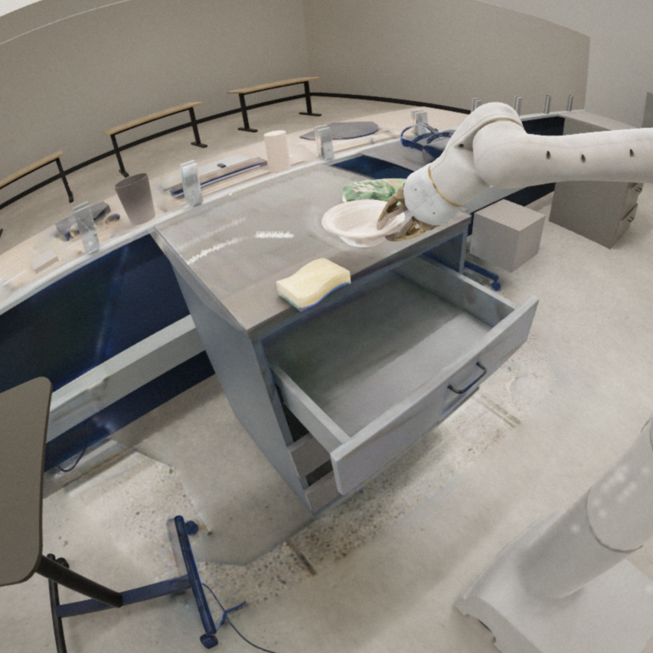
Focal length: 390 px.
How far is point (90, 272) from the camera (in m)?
1.06
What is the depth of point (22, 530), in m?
0.37
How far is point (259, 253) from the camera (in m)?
0.80
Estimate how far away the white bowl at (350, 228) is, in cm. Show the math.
Physical size ≈ 14.1 cm
Edges: (322, 223), (401, 223)
Size in pixels = 401 - 322 = 79 px
Depth = focal length · physical size / size in pixels = 390 · 14.1 / 79 = 69.6 cm
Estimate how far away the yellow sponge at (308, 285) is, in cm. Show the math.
Physical size ≈ 11.4 cm
Edges: (285, 299), (341, 267)
Size in pixels = √((341 - 285)² + (299 - 267)²) = 64 px
Depth = focal length · physical size / size in pixels = 390 · 11.4 / 64 = 69.5 cm
